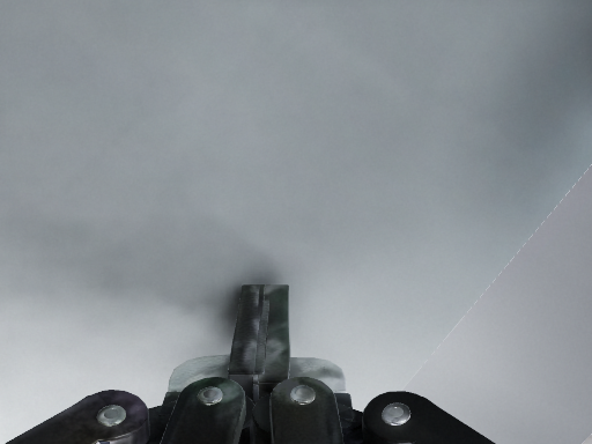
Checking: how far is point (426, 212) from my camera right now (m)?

0.175

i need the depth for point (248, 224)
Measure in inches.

6.3

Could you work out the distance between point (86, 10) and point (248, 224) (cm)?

5.8

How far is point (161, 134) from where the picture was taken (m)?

0.146

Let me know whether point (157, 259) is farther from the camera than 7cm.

yes

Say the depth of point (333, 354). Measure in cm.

18.4

